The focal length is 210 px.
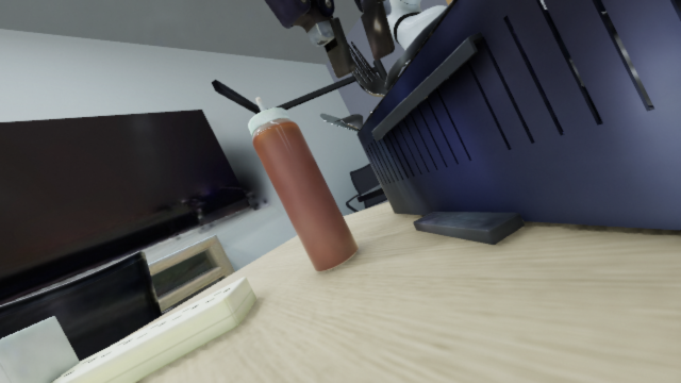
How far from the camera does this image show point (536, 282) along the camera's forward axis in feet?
0.239

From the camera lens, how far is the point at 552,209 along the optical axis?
92 millimetres

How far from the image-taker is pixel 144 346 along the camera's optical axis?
0.152 meters

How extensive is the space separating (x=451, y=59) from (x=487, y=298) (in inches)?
4.08

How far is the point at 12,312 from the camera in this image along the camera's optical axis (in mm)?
610

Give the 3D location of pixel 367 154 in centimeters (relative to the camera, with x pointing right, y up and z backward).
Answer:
(3.4, 4.6, -25.6)

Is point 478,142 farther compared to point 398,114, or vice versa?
point 398,114

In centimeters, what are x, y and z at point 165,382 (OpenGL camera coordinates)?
(-11.1, -12.1, -13.1)

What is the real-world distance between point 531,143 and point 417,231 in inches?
4.00

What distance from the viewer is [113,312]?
2.661 feet

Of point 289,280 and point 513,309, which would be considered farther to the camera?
point 289,280

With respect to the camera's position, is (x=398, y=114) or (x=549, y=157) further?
(x=398, y=114)

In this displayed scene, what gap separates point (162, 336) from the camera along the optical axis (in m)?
0.153

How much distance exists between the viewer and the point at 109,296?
0.805 m

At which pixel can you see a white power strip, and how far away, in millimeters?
[127,367], 150 millimeters

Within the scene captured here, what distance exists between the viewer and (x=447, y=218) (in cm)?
14.5
